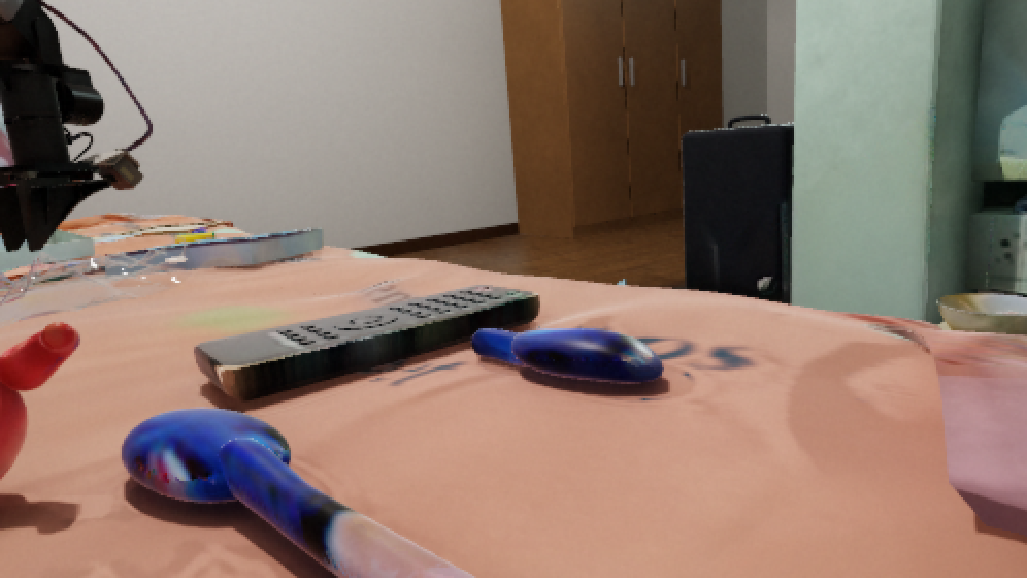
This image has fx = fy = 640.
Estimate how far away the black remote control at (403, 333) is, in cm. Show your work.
Real span ≈ 16.5 cm
Edge pixels: (205, 375), (539, 305)
Span in pixels = sqrt((539 - 205)^2 + (375 - 305)^2) = 341 px
Distance from the camera = focal length * real span / span in pixels = 640 * 16.5 / 341 = 31.0 cm
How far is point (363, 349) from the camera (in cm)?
29.0
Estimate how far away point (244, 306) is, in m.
0.472
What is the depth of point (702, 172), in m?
2.072
